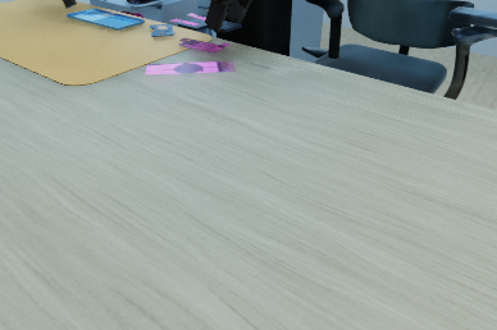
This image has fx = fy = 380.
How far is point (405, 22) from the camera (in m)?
1.473
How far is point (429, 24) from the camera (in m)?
1.408
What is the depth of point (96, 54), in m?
0.634
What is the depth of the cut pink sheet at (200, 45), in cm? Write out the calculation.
True size ~ 7.6 cm
Edge pixels: (181, 43), (223, 48)
Apparent size = sqrt((223 - 181)**2 + (48 - 43)**2) = 42 px
Distance = focal length * true size / apparent size = 380 * 7.6 / 42 = 68.8 cm
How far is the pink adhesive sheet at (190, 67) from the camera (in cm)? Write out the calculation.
True size ~ 13.4 cm
Edge pixels: (146, 69), (234, 66)
Apparent size = sqrt((234 - 146)**2 + (69 - 66)**2) = 88 px
Distance = focal length * true size / apparent size = 380 * 13.4 / 88 = 57.9 cm
